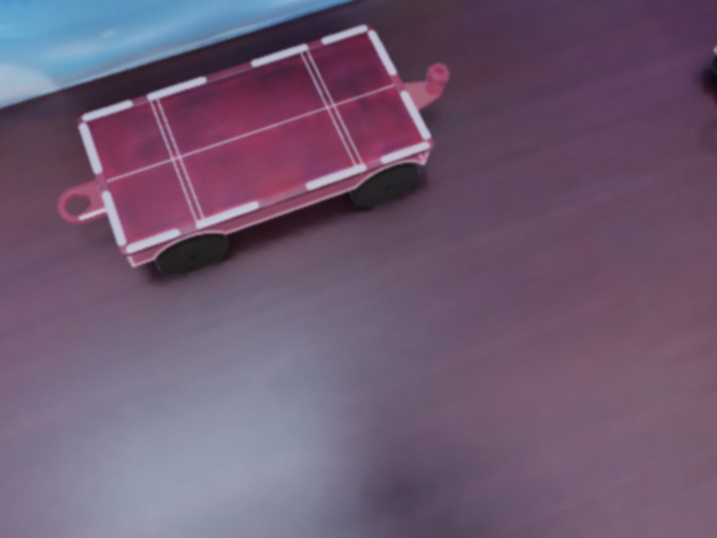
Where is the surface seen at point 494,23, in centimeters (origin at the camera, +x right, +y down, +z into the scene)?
(7.6, -14.1, 40.3)

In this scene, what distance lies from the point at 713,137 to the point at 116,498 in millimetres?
356

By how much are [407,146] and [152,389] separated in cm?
16.3

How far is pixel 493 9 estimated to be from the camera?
40.6 centimetres

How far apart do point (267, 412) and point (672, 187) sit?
241 millimetres

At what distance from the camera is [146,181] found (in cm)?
29.6

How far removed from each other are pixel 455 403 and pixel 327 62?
173 mm

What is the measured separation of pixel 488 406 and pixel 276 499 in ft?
0.351

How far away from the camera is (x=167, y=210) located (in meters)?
0.292

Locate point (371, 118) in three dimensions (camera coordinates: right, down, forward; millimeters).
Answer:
(4, -70, 318)

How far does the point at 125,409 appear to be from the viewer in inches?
11.85

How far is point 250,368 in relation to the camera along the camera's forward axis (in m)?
0.314

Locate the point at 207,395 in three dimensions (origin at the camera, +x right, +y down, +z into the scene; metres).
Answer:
(-0.072, 0.060, 0.307)

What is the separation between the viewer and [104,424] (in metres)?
0.297

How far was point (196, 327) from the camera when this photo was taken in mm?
319

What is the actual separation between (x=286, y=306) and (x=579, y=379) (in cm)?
14.3

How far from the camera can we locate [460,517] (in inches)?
11.73

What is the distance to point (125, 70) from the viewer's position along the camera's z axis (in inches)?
14.57
